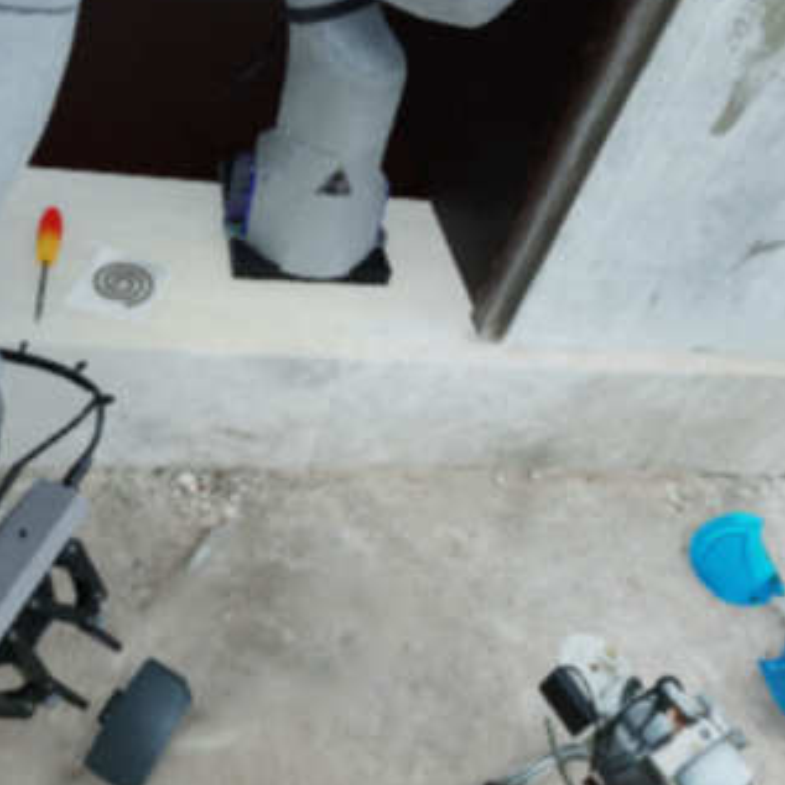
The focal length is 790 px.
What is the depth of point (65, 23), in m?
0.362
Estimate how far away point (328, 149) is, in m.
0.739
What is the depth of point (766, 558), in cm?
86.9
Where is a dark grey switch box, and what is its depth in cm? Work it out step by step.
Position in the image: (137, 731)
Opposite edges: (104, 706), (170, 746)
Apparent span = √((170 − 104)² + (746 − 706)²) = 77 px
True span ≈ 6.3 cm
Distance = focal length × true span / apparent span = 790 × 6.3 / 77 = 64.6 cm
